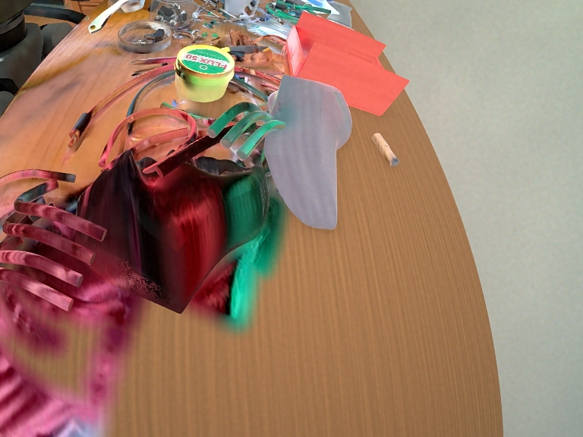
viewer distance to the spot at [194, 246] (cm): 22.1
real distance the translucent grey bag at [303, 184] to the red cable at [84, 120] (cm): 23.3
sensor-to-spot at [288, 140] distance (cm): 26.6
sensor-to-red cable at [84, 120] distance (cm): 23.4
